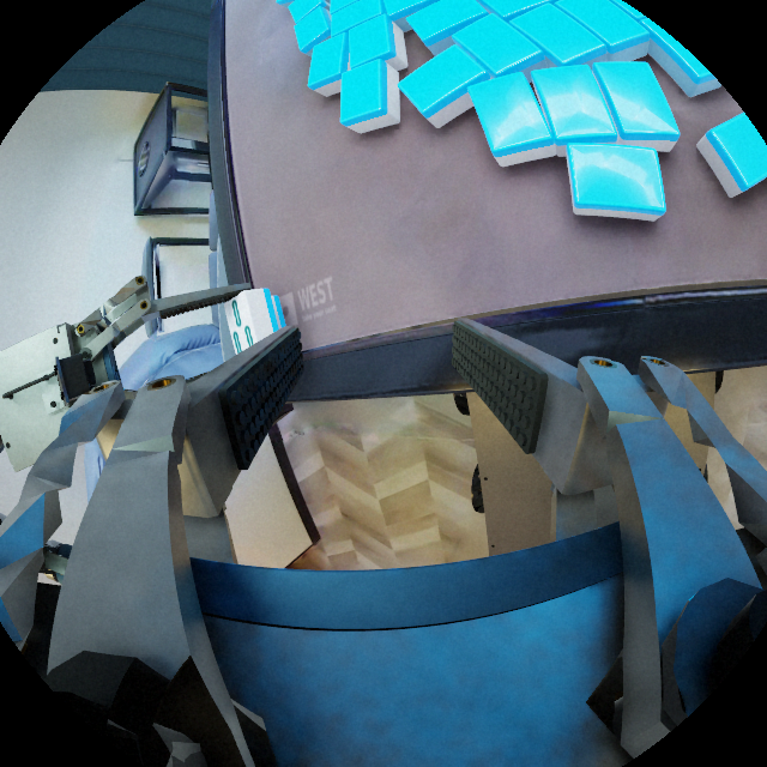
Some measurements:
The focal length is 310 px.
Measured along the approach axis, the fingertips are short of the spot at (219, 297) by 3 inches.
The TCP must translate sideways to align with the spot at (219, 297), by 5 inches left.
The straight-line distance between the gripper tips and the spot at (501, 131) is 5 inches.
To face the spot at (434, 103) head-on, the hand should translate 1 inch right and 6 inches up.
